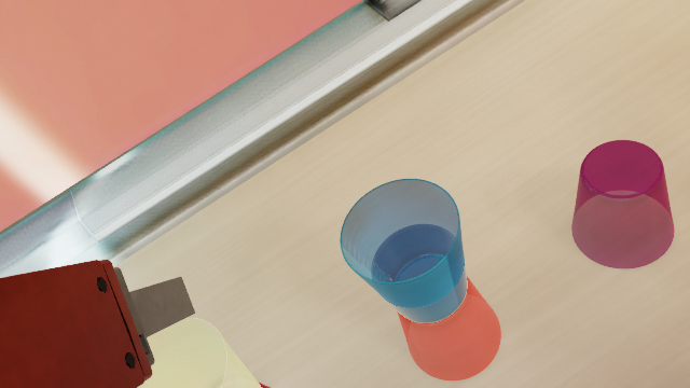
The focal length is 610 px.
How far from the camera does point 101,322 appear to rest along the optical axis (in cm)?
18.5

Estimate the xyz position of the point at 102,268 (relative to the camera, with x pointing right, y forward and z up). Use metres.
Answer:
(-0.079, 0.197, -0.024)

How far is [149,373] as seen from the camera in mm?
199

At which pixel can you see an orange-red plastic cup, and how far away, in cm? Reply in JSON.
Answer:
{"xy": [467, 335], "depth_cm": 43.8}

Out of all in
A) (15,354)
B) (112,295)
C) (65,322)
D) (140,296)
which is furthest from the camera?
(140,296)

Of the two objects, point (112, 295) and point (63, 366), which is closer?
point (63, 366)

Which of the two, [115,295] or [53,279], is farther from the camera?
[115,295]

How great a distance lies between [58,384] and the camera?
0.516 feet

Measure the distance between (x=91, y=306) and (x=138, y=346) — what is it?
0.078 ft

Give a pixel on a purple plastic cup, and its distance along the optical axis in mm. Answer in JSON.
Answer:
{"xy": [604, 220], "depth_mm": 449}

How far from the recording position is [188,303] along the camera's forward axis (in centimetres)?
30.9

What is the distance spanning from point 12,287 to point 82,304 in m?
0.03

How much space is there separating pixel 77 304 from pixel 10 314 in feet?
0.09

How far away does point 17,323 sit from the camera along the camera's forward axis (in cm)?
15.2

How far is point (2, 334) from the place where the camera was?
0.15 metres

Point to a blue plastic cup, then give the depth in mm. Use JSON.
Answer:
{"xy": [408, 247], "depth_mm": 420}

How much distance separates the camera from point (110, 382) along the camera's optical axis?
178mm

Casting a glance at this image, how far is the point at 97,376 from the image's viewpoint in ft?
0.57

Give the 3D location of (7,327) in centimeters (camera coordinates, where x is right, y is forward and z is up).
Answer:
(-8.3, 14.8, -3.3)
